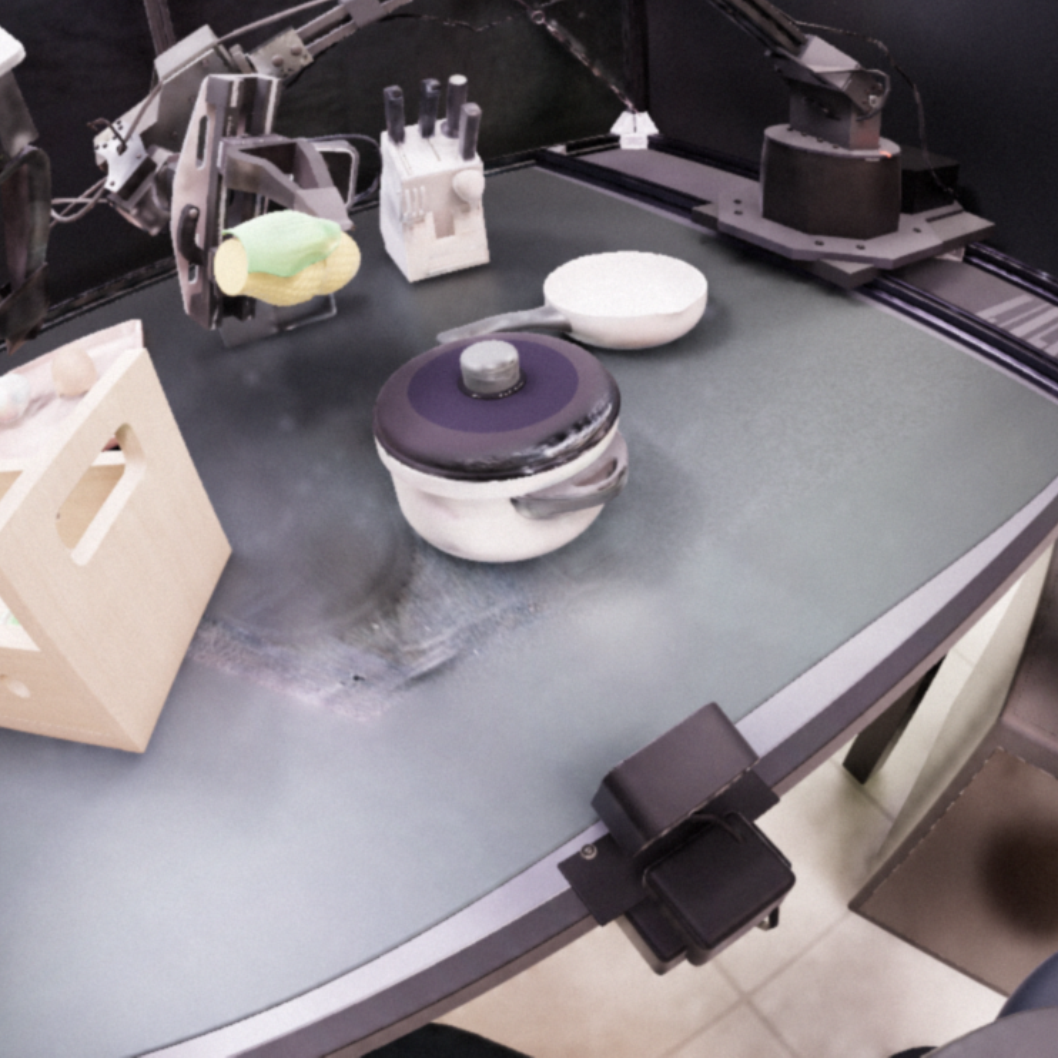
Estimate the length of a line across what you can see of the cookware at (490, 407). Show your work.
True size ~ 11.5 cm
Opposite edges: (373, 407), (620, 407)
Size in pixels = 620 - 373 = 247 px
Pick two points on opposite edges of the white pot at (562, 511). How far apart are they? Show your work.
True size ~ 10.9 cm
Opposite edges: (399, 503), (625, 483)
Size in pixels = sqrt((625 - 399)**2 + (503 - 483)**2) = 227 px
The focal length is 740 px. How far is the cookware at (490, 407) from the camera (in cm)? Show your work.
Depth = focal length * true size / size in pixels = 740 * 11.5 / 247 = 34.5 cm
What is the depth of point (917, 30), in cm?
56.6
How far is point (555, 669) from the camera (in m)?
0.305
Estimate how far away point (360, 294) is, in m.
0.614
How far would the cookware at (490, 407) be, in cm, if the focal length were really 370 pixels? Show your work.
Depth = focal length * true size / size in pixels = 370 * 11.5 / 247 = 17.2 cm
